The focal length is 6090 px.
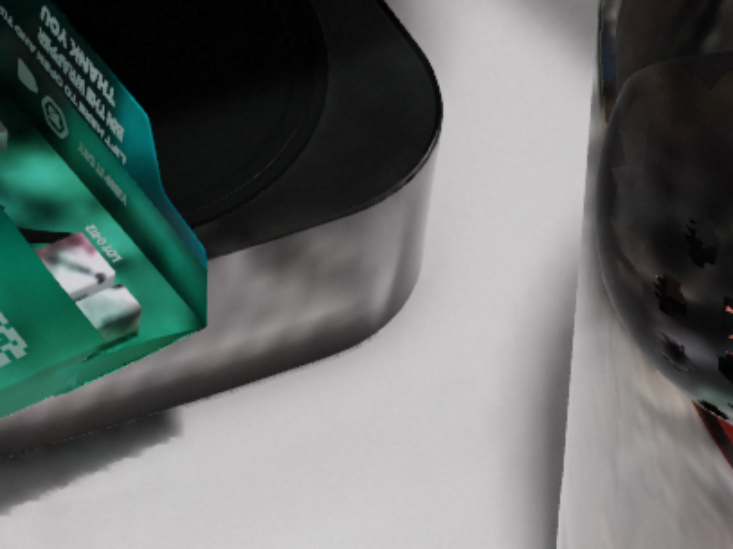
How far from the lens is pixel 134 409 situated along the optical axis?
1257 mm

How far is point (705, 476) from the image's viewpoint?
1.081 m

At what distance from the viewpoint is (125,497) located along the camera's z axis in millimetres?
1246

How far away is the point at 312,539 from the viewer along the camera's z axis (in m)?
1.243

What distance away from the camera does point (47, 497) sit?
124.4 cm

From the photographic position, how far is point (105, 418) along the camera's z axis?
125.5 centimetres

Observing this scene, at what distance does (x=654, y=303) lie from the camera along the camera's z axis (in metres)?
0.911

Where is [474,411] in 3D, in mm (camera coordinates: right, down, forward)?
(22, 28, 1271)

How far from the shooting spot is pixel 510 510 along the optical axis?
1.253 meters

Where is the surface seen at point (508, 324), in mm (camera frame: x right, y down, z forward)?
(30, 11, 1289)

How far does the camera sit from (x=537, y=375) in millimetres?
1280
